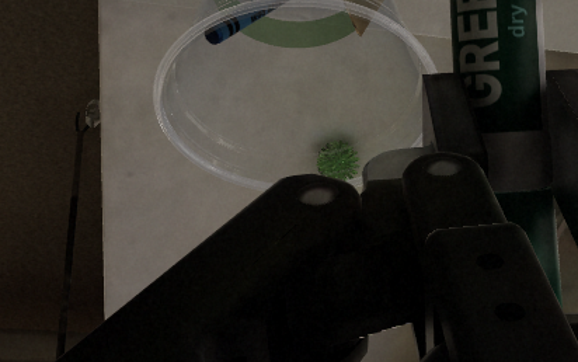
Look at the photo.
Q1. The surface at <27, 111> closer than the surface at <557, 10>?
Options: Yes | No
A1. No

Q2. Estimate the distance from the camera to the surface at <326, 256>.
Options: 7.9 centimeters | 11.9 centimeters | 3.6 centimeters | 5.3 centimeters
A2. 11.9 centimeters

Q3. Roughly how far is the surface at <326, 256> from the surface at <27, 111> in the actual scene?
Options: 400.4 centimeters | 203.8 centimeters
A3. 203.8 centimeters

Q4. For this image, determine the depth of the surface at <542, 261>.
Options: 15.8 centimeters | 7.3 centimeters
A4. 15.8 centimeters

Q5. As seen in the photo, which lies farther from the camera: the surface at <16, 35> or the surface at <504, 230>?
Options: the surface at <16, 35> | the surface at <504, 230>
A5. the surface at <16, 35>

Q6. How far does the surface at <237, 222> lie from the point of view of this shot?
Options: 38.1 centimeters | 21.1 centimeters | 11.7 centimeters
A6. 11.7 centimeters

